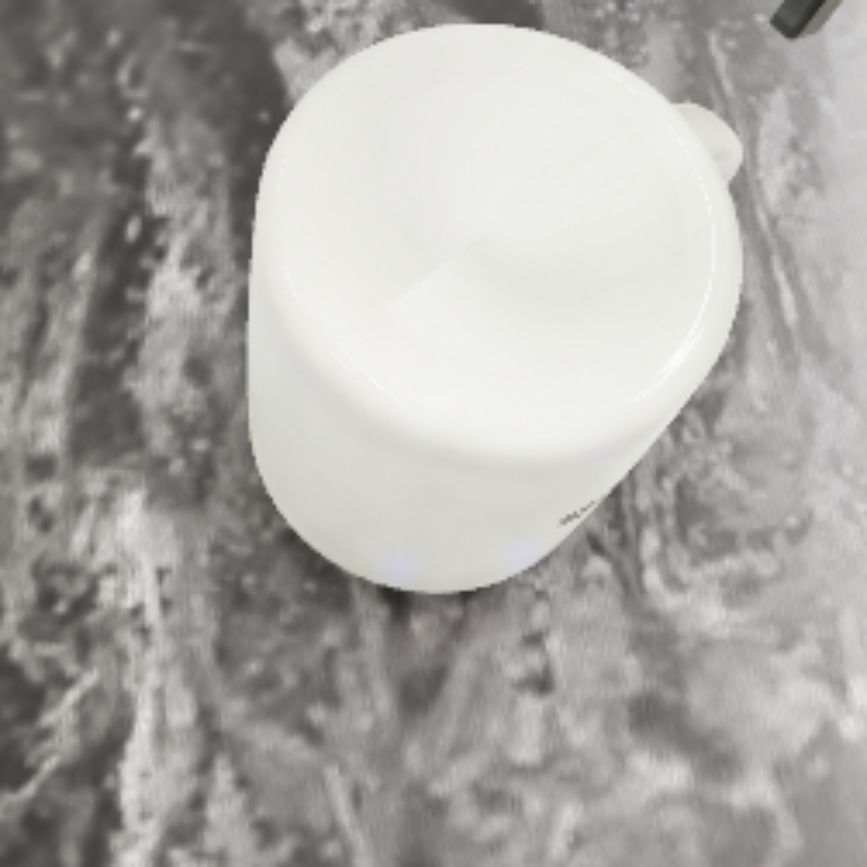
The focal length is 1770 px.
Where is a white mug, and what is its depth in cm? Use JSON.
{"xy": [533, 233], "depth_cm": 35.4}
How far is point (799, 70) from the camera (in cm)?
52.4
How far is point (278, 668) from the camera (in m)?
0.404
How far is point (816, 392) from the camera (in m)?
0.468
